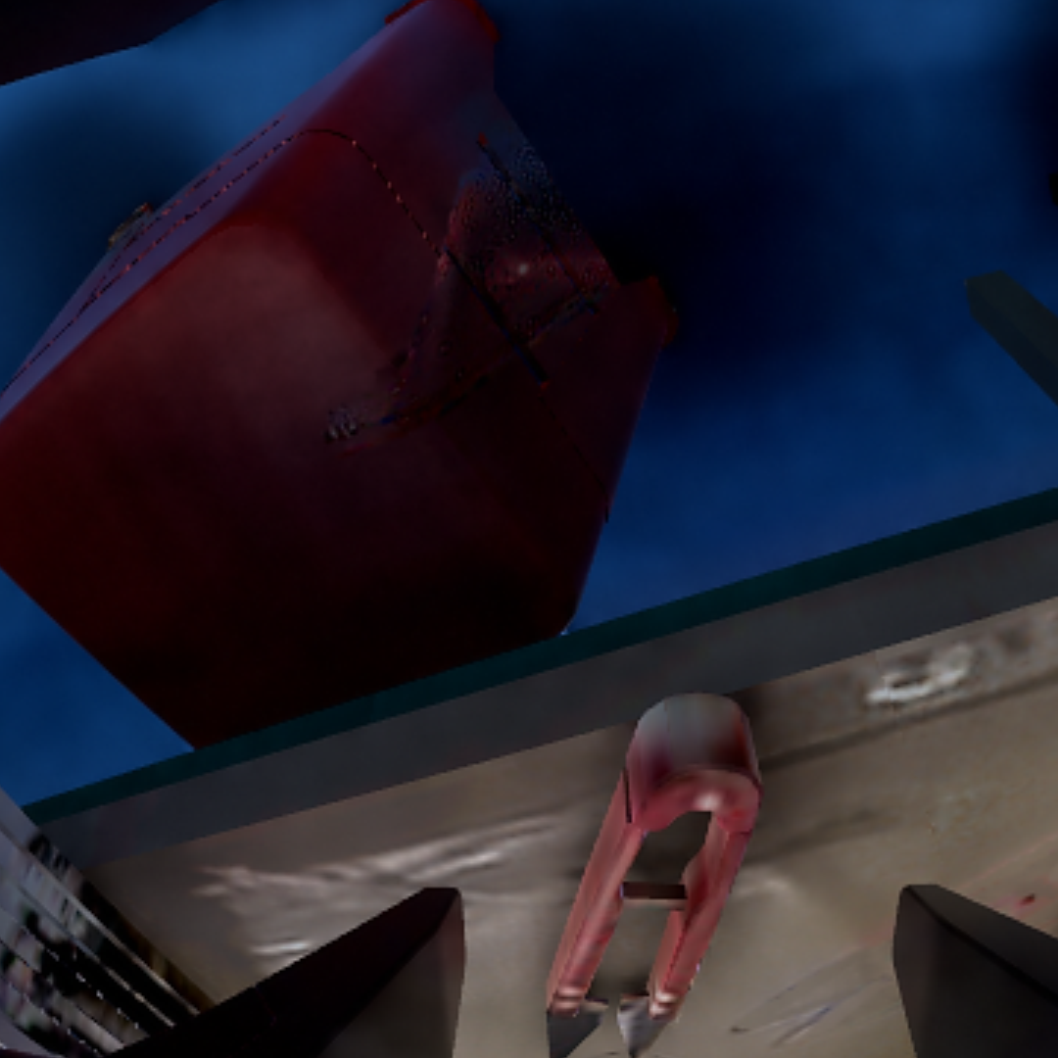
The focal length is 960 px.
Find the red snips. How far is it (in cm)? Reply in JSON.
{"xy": [683, 765], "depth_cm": 11.2}
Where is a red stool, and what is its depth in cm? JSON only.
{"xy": [280, 474], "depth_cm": 42.7}
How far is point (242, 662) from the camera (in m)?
0.501
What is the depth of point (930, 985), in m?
0.094
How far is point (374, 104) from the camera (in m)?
0.452
